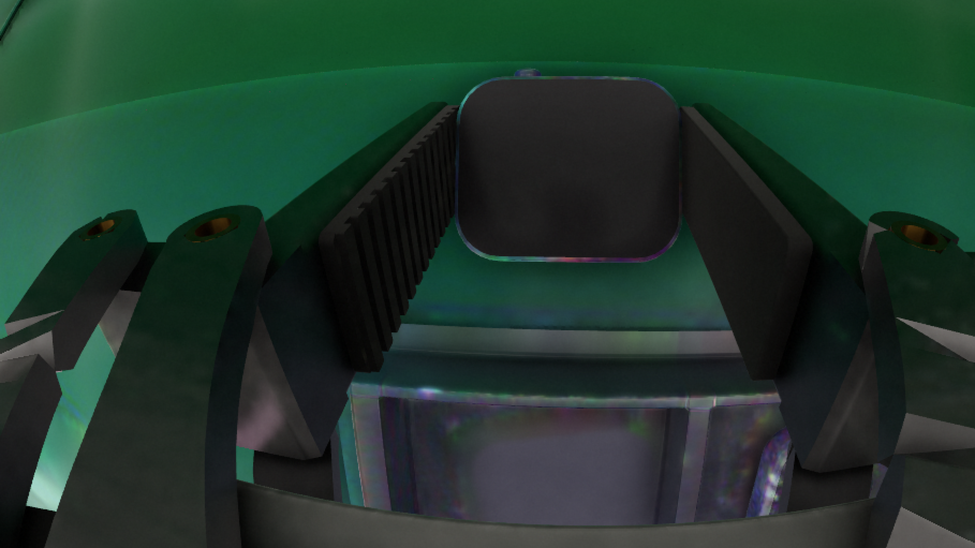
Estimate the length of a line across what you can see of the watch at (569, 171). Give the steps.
Physical size ≈ 3.8 cm
Edge pixels: (569, 76), (569, 261)
Size in the image = 261 − 76 = 185 px
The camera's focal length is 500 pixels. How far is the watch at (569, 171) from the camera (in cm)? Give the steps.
Distance = focal length × physical size ÷ size in the image = 500 × 3.8 ÷ 185 = 10.3 cm
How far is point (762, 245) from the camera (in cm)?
5.7
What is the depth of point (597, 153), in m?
0.101
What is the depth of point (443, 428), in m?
0.125
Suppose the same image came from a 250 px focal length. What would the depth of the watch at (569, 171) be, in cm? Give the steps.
Distance = focal length × physical size ÷ size in the image = 250 × 3.8 ÷ 185 = 5.1 cm
